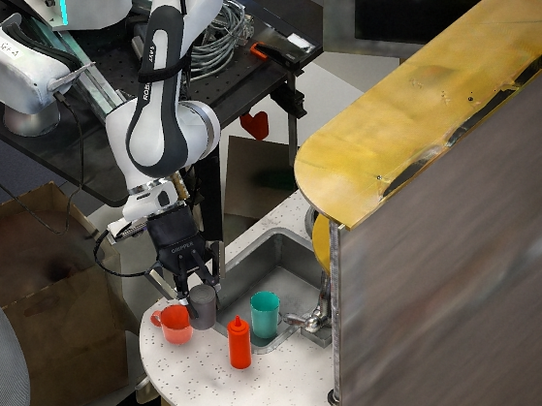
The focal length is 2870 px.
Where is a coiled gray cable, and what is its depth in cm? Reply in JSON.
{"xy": [227, 14], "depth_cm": 489.0}
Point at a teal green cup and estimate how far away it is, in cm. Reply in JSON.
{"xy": [269, 320], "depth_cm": 466.8}
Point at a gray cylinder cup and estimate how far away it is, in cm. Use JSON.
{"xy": [203, 296], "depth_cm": 449.4}
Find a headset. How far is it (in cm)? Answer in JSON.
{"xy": [35, 75], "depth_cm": 465.9}
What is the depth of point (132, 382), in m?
5.309
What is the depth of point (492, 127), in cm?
440.4
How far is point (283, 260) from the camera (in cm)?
480.8
